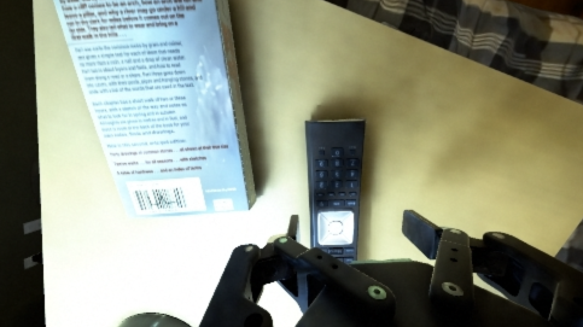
Q: in the end effector's frame, how should the end effector translate to align with the point at (283, 226)?
A) 62 mm right / 24 mm down
B) 62 mm right / 24 mm up
C) 62 mm left / 24 mm down
D) 62 mm left / 24 mm up
-> C)
From the TCP, which is closer: the point at (255, 38) or the point at (293, 77)?
A) the point at (293, 77)
B) the point at (255, 38)
-> A)
Along the viewing direction, how far away is the point at (283, 226)?
A) 196 mm
B) 119 mm
-> A)
